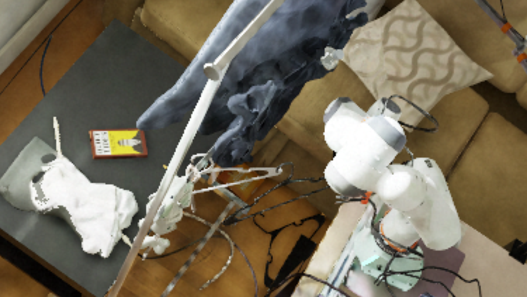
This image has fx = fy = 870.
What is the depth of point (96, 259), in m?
2.720
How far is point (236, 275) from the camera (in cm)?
333.5
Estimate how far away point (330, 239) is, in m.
2.652
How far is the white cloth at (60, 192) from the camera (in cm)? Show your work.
Real size: about 40.8 cm
Edges: (12, 162), (122, 231)
Apparent size = sqrt((122 - 12)^2 + (231 - 162)^2) = 130 px
Distance = focal length * real size / apparent size = 870 * 40.8 / 130 = 273.0 cm
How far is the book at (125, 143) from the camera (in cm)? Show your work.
Real size: about 18.2 cm
Edges: (91, 145), (145, 142)
Apparent size = sqrt((145 - 91)^2 + (145 - 142)^2) = 54 px
Distance = focal length * real size / apparent size = 870 * 18.2 / 54 = 293.2 cm
